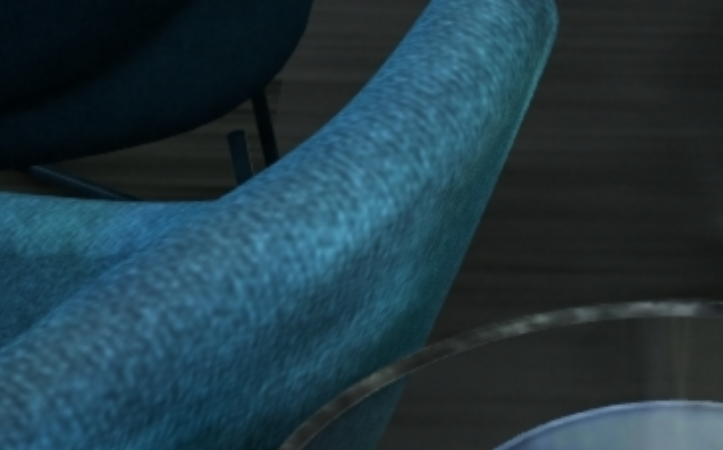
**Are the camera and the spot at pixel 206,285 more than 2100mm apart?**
No

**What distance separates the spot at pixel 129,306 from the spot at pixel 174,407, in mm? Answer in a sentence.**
The distance is about 36mm.

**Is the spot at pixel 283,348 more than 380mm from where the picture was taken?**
Yes

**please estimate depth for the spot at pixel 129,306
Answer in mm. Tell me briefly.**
Around 878mm.

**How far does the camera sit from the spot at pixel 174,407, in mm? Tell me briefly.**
Around 893mm.

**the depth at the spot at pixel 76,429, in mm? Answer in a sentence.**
Its depth is about 855mm.

